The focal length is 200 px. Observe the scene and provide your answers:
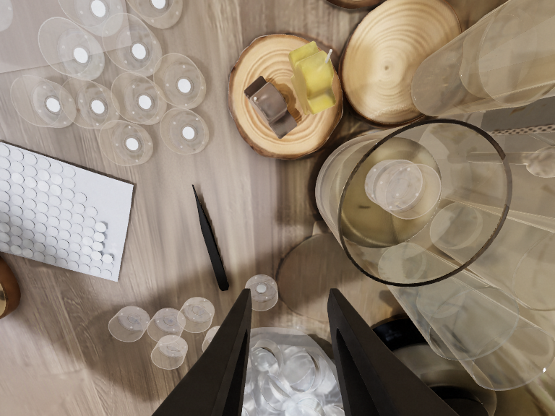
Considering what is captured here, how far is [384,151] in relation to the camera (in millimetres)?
156

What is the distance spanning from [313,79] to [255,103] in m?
0.039

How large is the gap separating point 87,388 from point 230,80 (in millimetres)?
413

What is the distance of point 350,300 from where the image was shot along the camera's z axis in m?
0.240

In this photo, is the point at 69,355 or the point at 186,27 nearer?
the point at 186,27

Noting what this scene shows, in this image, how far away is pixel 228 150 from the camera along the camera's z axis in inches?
7.47

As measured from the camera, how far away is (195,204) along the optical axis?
203mm

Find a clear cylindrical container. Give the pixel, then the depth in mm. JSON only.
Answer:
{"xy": [485, 310], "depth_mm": 167}

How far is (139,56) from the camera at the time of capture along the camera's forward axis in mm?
164

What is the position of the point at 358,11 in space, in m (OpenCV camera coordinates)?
(0.065, -0.159, 0.164)

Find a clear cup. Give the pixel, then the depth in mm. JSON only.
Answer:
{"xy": [173, 126], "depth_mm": 180}

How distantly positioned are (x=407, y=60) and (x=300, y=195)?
14.2 cm

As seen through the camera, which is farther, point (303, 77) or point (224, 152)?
point (224, 152)

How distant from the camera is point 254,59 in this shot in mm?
162

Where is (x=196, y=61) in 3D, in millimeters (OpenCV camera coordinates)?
(-67, -123, 170)

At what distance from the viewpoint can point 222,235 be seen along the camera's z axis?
0.213 m

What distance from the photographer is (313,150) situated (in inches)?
7.28

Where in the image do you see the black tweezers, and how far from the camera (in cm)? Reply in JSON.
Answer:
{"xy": [221, 274], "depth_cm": 22.0}

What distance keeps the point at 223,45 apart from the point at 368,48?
118 millimetres

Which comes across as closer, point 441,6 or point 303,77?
point 303,77
